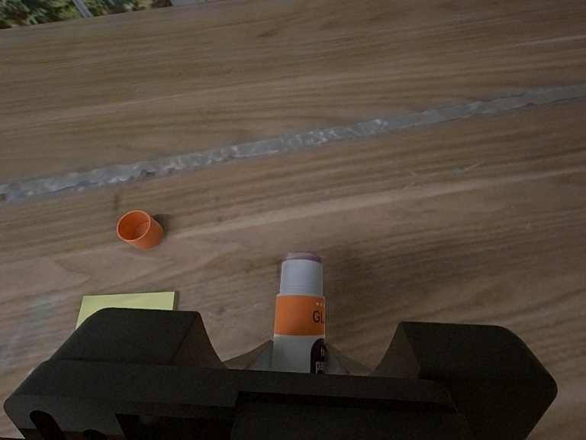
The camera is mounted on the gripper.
**Which of the small orange toy cup seen at (151, 231) and pixel (130, 111) is the camera farther from?
(A) pixel (130, 111) (B) the small orange toy cup seen at (151, 231)**
A

**How much larger is the depth of pixel (547, 133) than that of pixel (55, 296)?
(A) 11.2 centimetres (B) 5.3 centimetres**
B

**please estimate depth for pixel (462, 283)
(A) 23.3 centimetres (B) 9.4 centimetres (C) 14.8 centimetres (D) 5.9 centimetres**
A

**Is pixel (156, 94) or is pixel (213, 253) the farther one from the camera?
(A) pixel (213, 253) (B) pixel (156, 94)**
B

